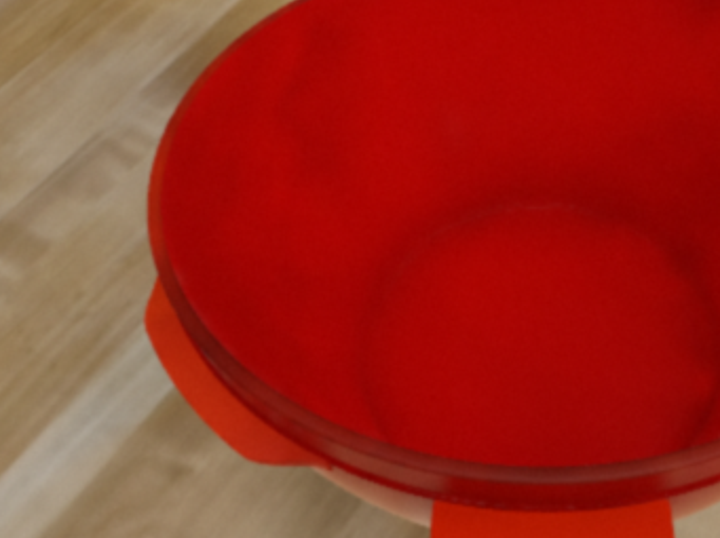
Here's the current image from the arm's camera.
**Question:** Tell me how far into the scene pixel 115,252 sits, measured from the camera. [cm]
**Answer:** ~28.5 cm

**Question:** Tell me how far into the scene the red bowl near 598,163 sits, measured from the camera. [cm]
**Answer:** ~18.4 cm

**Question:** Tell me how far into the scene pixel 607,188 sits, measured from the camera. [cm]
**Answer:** ~18.7 cm

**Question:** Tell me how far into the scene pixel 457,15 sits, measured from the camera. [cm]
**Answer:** ~16.9 cm

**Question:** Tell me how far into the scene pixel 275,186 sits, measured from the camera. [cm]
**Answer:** ~16.2 cm

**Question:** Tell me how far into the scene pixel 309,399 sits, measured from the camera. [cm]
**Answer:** ~14.1 cm

